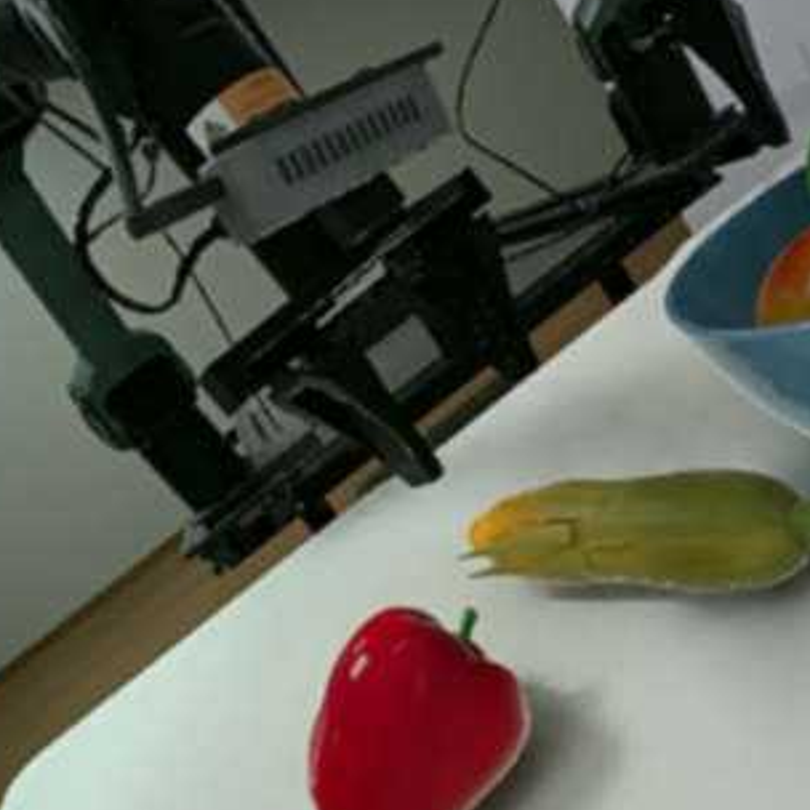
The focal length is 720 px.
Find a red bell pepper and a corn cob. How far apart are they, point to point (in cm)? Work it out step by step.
Red bell pepper: at (390, 731), depth: about 25.6 cm
Corn cob: at (683, 526), depth: about 27.9 cm
Difference in the image plane: about 13.4 cm
Depth difference = 27.9 - 25.6 = 2.3 cm
Straight-line distance = sqrt(difference in the image plane^2 + depth difference^2) = sqrt(13.4^2 + 2.3^2) = 13.6 cm
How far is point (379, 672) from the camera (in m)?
0.26
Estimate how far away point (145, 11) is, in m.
0.26
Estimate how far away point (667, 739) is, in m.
0.26
